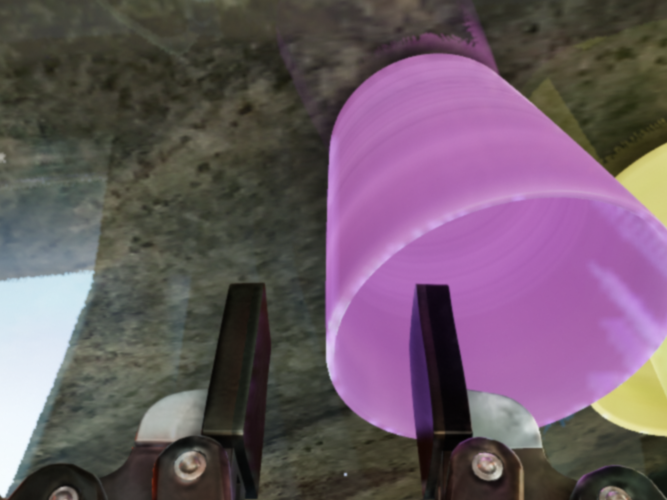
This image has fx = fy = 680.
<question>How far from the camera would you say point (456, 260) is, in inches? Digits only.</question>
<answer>8.2</answer>
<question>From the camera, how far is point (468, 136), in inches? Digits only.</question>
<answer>5.5</answer>
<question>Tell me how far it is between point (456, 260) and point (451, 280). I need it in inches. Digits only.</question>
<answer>0.3</answer>
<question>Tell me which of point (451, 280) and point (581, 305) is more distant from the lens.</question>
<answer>point (451, 280)</answer>
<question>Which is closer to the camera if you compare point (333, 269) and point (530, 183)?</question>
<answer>point (530, 183)</answer>
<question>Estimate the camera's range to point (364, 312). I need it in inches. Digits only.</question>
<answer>7.1</answer>
